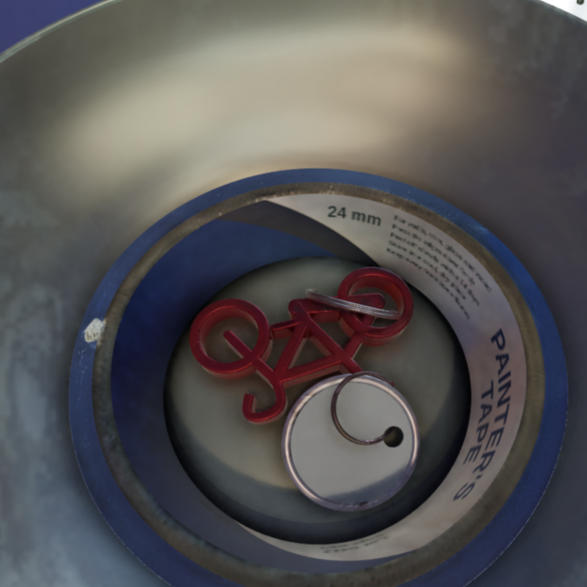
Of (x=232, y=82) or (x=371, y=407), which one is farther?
(x=232, y=82)

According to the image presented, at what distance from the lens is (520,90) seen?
0.067m

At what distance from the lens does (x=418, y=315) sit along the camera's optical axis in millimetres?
85

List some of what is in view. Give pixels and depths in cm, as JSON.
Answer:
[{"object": "white key tag", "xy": [327, 457], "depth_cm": 6.3}, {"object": "keychain", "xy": [390, 283], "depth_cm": 8.4}]

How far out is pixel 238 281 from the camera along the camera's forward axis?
0.305 feet

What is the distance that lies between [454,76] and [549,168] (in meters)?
0.040

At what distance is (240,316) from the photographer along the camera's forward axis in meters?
0.086

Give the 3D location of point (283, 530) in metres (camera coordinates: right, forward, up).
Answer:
(-0.001, 0.059, -0.053)

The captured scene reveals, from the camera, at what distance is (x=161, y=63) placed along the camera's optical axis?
3.07 inches

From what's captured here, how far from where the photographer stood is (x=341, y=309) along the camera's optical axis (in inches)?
3.15

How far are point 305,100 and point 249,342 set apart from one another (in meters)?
0.078

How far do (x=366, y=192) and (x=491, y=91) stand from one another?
5.7 centimetres

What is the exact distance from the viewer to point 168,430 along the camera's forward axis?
72mm

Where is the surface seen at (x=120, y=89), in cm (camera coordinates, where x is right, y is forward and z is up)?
(-5.2, 7.6, 6.2)

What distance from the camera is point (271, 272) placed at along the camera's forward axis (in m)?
0.094

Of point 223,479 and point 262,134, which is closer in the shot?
point 223,479

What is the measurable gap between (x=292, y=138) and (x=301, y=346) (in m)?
0.068
